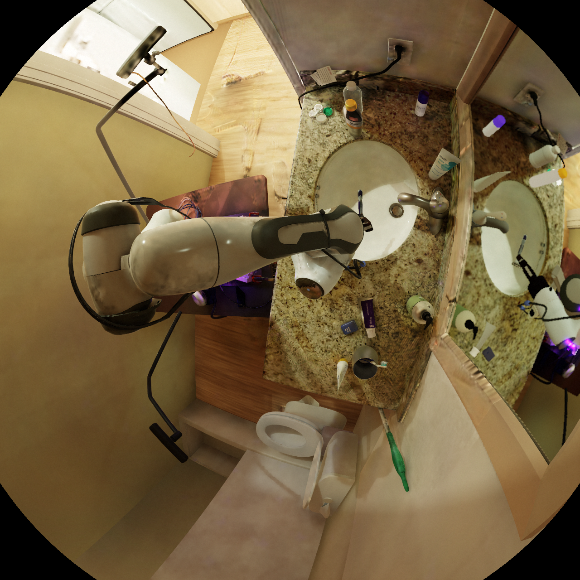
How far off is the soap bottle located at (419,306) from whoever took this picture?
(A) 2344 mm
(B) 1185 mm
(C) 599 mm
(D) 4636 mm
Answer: C
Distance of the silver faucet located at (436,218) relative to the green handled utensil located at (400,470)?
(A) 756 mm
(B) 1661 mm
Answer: A
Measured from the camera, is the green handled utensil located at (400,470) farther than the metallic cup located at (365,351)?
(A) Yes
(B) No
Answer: B
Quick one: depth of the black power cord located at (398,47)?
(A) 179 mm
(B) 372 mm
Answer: B
